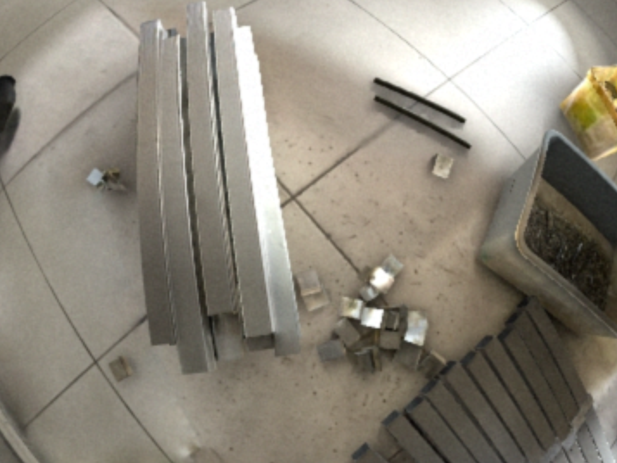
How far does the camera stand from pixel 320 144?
0.43m

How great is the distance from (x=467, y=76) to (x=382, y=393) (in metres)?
0.46

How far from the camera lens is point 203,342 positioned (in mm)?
255

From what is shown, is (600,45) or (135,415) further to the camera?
(600,45)

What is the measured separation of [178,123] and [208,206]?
0.09 m

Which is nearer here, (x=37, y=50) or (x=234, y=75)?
(x=234, y=75)

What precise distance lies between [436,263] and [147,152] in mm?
329

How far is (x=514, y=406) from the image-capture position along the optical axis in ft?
1.12

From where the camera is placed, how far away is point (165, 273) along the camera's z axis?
0.27 metres

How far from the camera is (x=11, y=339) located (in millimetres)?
339

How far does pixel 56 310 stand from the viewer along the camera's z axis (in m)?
0.35

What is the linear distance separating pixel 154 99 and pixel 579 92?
60.1 centimetres

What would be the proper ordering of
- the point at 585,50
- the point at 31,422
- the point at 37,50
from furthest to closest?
the point at 585,50
the point at 37,50
the point at 31,422

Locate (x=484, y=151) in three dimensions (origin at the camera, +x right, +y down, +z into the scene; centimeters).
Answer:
(24.3, -11.4, 44.8)

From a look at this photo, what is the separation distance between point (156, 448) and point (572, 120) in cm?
76.5

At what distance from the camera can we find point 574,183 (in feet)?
1.24

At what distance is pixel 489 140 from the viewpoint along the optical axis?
45.3cm

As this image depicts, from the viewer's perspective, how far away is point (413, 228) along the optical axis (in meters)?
0.41

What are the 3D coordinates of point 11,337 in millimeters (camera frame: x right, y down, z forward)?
(-387, 131, 339)

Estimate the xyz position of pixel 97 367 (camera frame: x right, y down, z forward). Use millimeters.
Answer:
(-243, 154, 343)

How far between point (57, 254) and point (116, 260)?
0.09 metres

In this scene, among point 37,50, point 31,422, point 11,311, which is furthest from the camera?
point 37,50

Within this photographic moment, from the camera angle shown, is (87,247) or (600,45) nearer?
(87,247)
